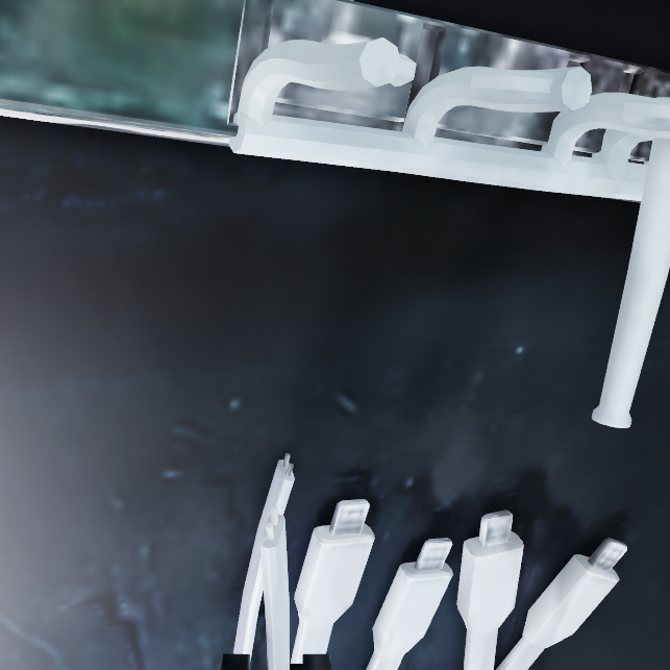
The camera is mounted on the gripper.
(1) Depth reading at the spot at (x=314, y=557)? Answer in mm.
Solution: 162 millimeters.
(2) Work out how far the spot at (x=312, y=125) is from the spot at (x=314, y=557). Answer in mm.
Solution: 80 millimeters.
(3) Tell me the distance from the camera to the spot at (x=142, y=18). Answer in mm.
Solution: 102 millimeters.
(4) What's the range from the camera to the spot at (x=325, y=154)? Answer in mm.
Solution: 114 millimeters.
